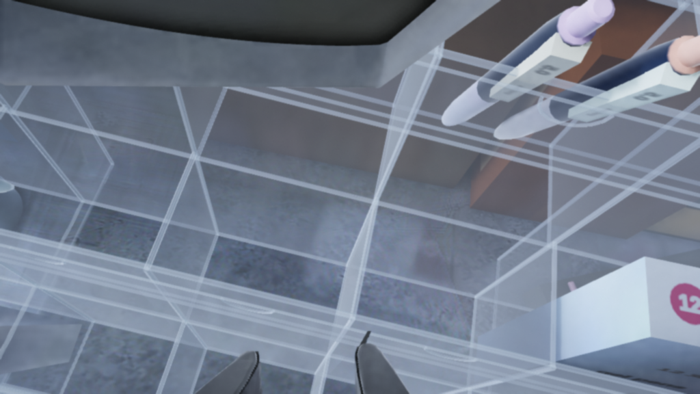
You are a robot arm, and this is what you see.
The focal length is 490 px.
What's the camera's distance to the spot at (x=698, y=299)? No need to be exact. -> 16 centimetres.
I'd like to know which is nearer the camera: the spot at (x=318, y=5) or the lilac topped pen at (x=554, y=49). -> The spot at (x=318, y=5).
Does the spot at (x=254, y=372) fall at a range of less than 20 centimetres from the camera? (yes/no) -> Yes.
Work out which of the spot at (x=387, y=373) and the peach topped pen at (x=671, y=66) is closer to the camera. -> The spot at (x=387, y=373).
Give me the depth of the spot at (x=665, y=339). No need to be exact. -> 15 centimetres.
